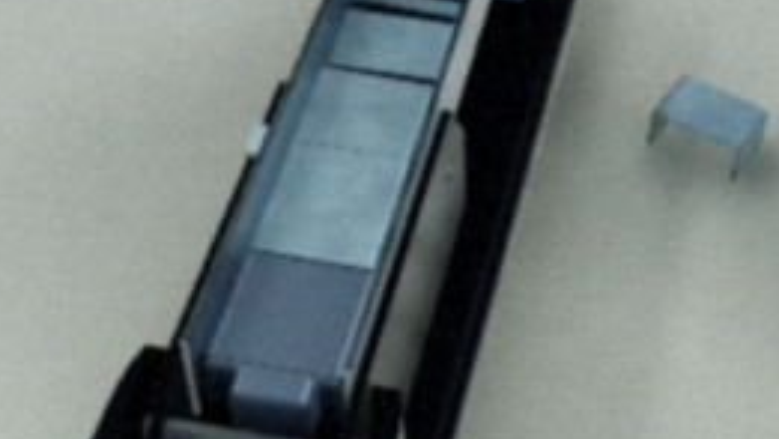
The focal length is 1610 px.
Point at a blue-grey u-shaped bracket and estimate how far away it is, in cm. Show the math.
Pixel: (720, 120)
Edge pixels: (659, 103), (757, 149)
Apparent span = √((757 − 659)² + (149 − 103)²) = 108 px
True span ≈ 1.4 cm
Distance = focal length × true span ÷ apparent span = 1610 × 1.4 ÷ 108 = 20.9 cm
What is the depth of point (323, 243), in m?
0.160
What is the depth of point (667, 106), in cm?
21.0
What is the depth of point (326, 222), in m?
0.162
